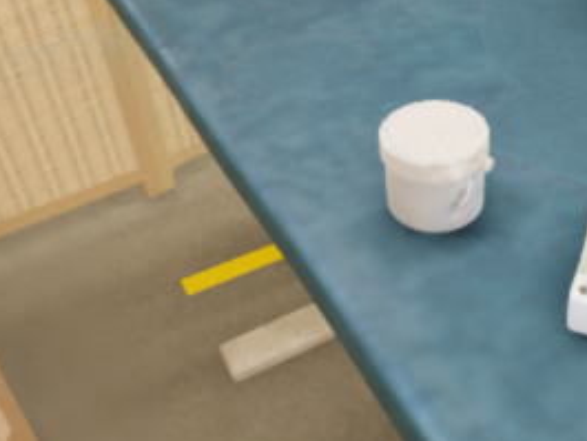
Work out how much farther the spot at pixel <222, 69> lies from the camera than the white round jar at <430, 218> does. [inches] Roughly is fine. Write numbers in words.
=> Six inches
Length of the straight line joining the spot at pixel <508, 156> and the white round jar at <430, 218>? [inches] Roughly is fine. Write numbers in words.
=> Three inches
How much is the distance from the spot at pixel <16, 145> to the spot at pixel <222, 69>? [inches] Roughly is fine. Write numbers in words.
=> Forty-three inches
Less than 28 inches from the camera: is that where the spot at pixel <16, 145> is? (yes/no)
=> No
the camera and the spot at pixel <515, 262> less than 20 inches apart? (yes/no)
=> Yes
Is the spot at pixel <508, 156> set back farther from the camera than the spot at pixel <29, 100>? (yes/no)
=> No
